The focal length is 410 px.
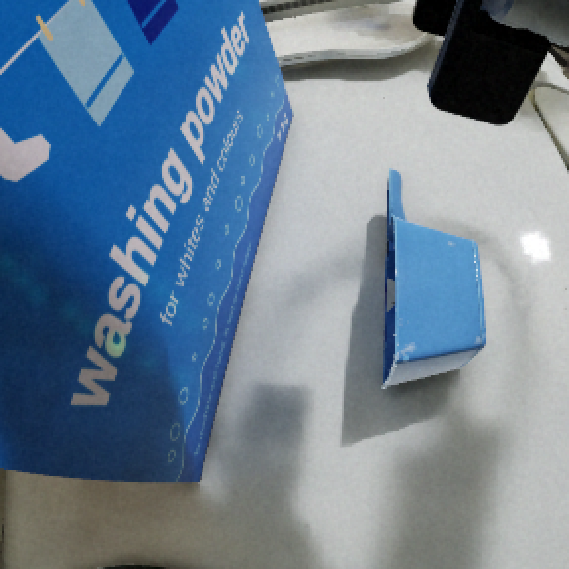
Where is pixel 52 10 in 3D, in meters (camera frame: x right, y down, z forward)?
(-0.073, -0.079, 0.091)

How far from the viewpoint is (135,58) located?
0.436 feet

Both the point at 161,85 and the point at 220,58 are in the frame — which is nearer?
the point at 161,85

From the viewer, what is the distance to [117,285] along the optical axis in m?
0.148

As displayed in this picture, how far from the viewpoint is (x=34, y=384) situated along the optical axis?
0.113 m

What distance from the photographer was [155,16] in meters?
0.136

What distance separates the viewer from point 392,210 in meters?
0.220

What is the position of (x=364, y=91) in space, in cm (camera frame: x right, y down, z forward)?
(6.9, -16.4, 32.0)

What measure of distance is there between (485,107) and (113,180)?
123 millimetres

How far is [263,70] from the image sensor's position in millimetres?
252

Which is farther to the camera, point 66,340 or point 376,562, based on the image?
point 376,562

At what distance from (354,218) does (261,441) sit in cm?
15.6

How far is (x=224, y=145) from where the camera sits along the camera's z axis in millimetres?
215

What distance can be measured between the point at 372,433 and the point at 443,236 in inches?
4.47

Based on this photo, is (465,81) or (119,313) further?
(119,313)

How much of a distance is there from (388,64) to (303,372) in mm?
278

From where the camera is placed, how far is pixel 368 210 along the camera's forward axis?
273 mm
